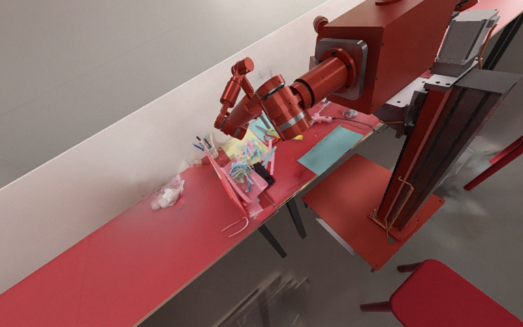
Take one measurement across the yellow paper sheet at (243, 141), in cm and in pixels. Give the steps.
True span ~ 21.3 cm
Edge pixels: (225, 154), (254, 134)
Apparent span = sqrt((254 - 225)**2 + (154 - 134)**2) = 35 px
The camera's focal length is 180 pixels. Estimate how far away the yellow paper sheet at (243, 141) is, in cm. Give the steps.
Distance = focal length * true span / apparent span = 180 * 21.3 / 35 = 109.5 cm
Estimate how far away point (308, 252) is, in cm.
128.0
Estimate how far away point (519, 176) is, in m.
1.188
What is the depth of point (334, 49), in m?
0.442
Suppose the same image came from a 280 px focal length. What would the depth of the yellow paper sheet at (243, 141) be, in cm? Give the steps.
Distance = focal length * true span / apparent span = 280 * 21.3 / 35 = 170.4 cm
